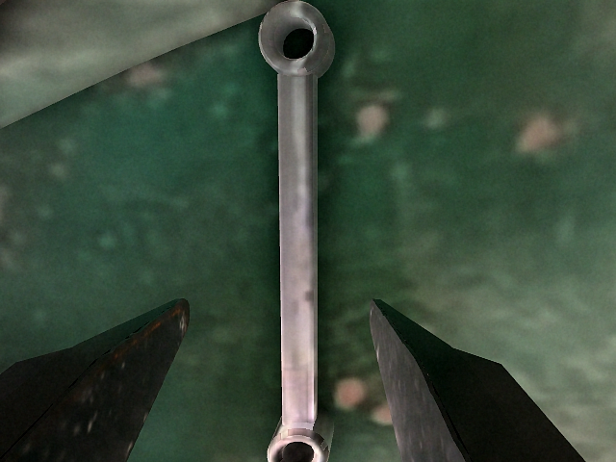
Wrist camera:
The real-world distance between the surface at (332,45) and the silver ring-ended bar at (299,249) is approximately 5.6 cm.
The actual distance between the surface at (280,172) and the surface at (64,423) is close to 7.0 cm.
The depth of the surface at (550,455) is 3.3 cm.
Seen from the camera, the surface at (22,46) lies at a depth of 7.5 cm.
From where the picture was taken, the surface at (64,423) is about 4.0 cm away.
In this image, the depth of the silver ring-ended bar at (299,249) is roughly 9.8 cm.
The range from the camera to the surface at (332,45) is 9.1 cm.
